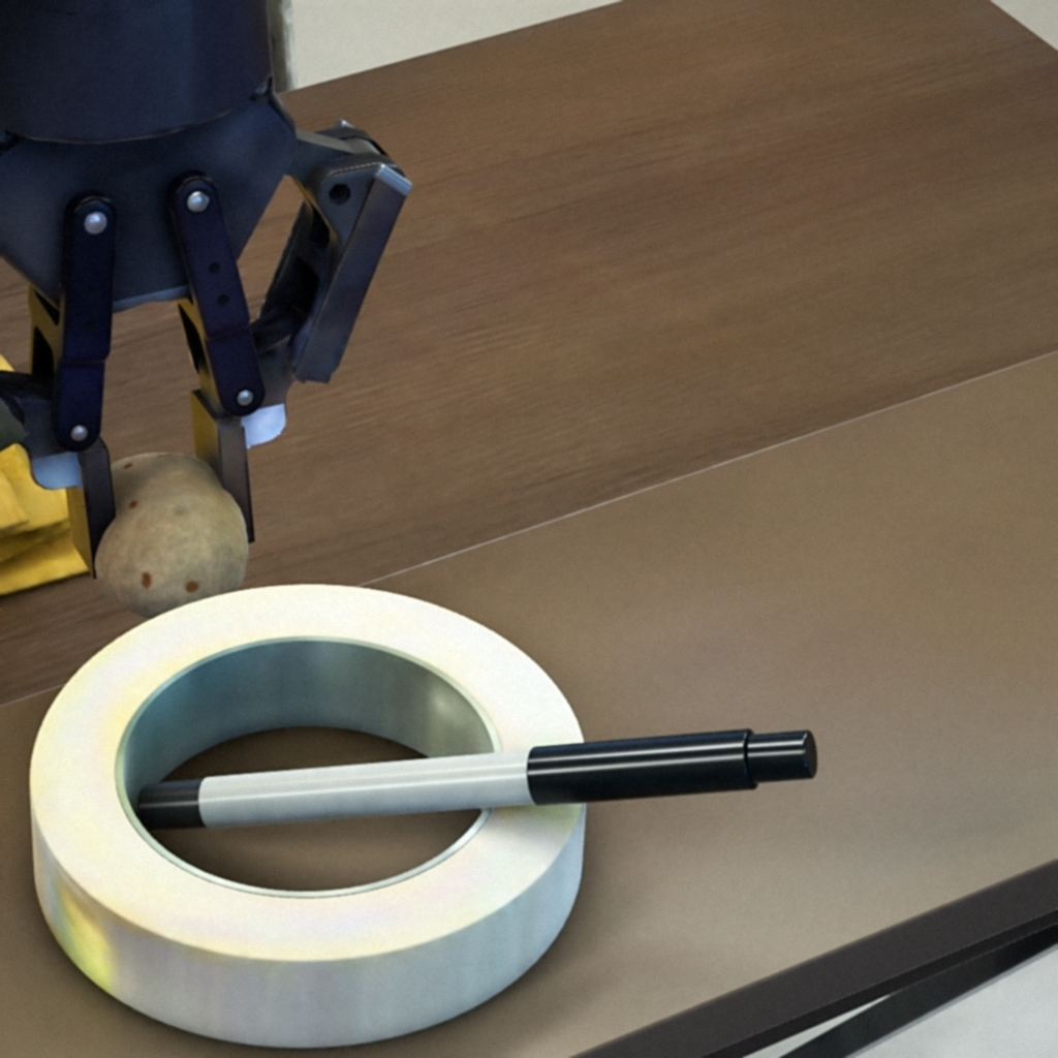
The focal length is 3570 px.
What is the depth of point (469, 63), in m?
1.25
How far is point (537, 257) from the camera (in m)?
1.15
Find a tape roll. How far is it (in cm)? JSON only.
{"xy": [231, 939], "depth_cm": 68.3}
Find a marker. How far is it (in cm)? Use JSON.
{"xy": [170, 809], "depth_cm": 72.8}
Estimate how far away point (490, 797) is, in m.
0.71
